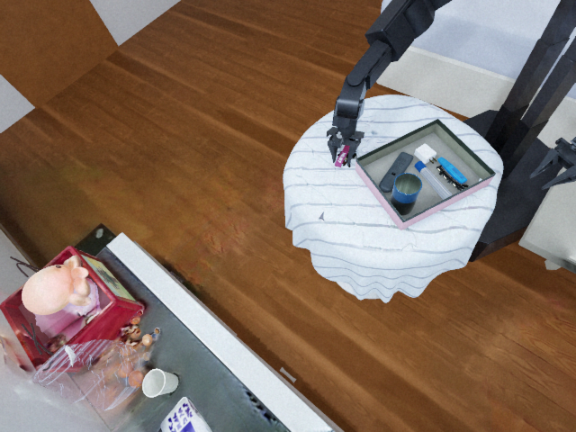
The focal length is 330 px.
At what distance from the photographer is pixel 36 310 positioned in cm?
104.4

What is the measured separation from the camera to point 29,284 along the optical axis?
1.051 meters

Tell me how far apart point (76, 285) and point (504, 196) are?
67.14 inches

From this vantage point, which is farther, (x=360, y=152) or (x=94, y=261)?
(x=94, y=261)

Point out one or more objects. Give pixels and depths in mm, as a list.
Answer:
- plush toy (50, 283): 1042 mm
- white cup (165, 383): 1006 mm
- clear plastic tube (427, 173): 954 mm

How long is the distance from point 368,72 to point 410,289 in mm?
661

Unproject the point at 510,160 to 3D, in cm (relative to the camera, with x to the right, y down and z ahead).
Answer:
(91.6, -22.8, 136.6)

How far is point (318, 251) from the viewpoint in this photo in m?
1.058

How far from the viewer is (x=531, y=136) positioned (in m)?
1.255

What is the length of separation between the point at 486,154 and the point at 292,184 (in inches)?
22.92

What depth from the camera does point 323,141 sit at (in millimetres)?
1097

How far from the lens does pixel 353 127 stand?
3.124ft

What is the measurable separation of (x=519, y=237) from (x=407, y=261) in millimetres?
973

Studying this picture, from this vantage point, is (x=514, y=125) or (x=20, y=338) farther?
(x=514, y=125)

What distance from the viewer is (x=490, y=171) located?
89.8 centimetres

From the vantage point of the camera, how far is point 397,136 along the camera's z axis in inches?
42.16

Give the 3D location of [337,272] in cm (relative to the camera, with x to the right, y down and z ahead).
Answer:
(16.2, 18.2, 107.7)

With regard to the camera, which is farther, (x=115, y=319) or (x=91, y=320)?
(x=115, y=319)
